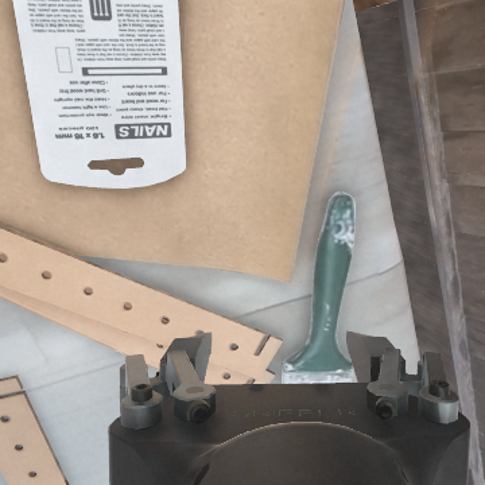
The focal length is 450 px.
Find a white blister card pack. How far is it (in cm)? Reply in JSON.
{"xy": [121, 84], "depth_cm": 22.1}
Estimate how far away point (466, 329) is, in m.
0.755
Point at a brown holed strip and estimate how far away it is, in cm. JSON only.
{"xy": [108, 294], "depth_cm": 26.3}
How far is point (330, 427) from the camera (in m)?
0.088
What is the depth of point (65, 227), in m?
0.250
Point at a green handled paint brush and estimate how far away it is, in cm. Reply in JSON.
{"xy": [314, 368], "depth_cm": 29.8}
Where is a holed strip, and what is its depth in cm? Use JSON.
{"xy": [16, 429], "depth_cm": 28.7}
